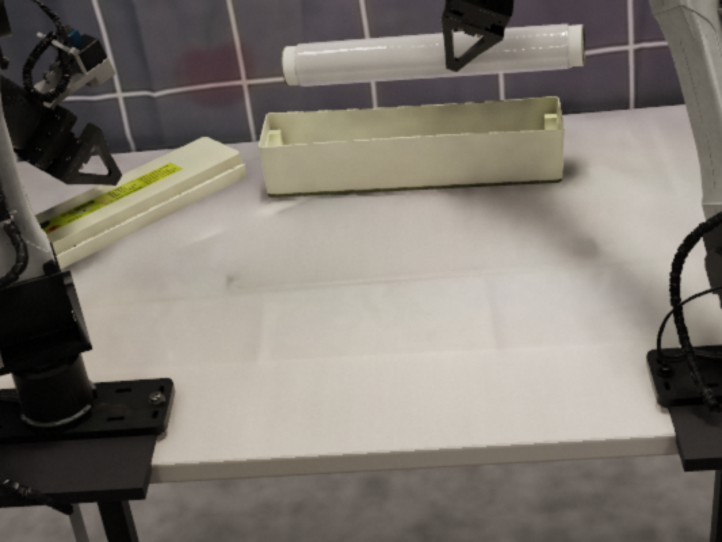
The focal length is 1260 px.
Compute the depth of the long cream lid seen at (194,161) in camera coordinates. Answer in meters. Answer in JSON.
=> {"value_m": 1.46}
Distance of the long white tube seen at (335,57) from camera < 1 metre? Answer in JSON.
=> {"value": false}
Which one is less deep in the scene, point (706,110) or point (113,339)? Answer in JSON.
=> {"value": "point (706,110)"}
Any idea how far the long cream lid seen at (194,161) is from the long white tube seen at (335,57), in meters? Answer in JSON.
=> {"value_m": 0.21}
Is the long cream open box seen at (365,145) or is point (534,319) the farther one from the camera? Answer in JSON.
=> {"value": "long cream open box seen at (365,145)"}
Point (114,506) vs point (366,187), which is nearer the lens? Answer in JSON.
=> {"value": "point (366,187)"}
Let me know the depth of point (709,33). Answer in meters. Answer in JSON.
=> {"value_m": 0.99}
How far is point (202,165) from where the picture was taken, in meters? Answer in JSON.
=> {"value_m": 1.45}
